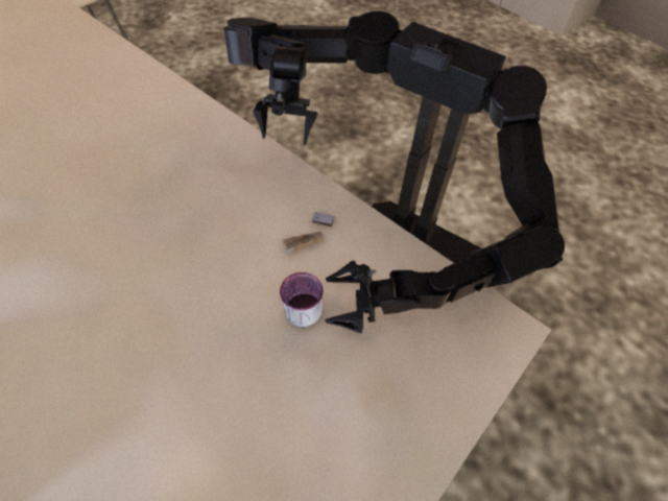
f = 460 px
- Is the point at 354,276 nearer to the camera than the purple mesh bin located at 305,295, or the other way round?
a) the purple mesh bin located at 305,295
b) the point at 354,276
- b) the point at 354,276
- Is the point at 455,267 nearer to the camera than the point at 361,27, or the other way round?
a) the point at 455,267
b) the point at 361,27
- a) the point at 455,267
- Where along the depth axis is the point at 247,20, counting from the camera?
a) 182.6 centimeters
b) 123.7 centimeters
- b) 123.7 centimeters
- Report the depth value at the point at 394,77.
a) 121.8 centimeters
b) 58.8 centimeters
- a) 121.8 centimeters
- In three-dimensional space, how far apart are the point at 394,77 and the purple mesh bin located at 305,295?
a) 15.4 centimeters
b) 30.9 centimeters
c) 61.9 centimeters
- c) 61.9 centimeters
